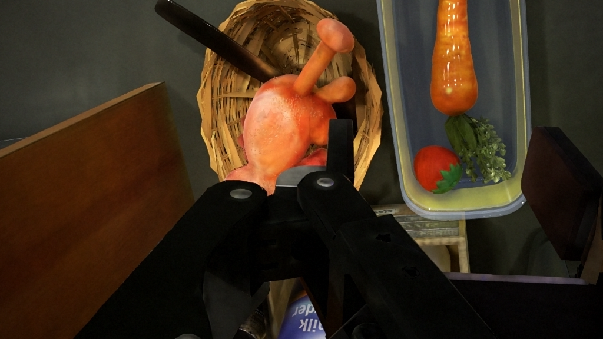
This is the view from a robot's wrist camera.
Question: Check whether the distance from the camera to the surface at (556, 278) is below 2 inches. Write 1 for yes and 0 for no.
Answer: 0

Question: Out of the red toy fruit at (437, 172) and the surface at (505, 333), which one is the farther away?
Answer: The red toy fruit at (437, 172).

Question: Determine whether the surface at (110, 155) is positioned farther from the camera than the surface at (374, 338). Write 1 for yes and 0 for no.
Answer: 1

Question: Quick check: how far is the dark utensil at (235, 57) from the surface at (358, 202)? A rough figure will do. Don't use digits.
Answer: Sixteen inches.

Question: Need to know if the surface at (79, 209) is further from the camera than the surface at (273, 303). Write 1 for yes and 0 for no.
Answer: 0

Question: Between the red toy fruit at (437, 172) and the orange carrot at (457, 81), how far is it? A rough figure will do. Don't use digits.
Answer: Three inches.

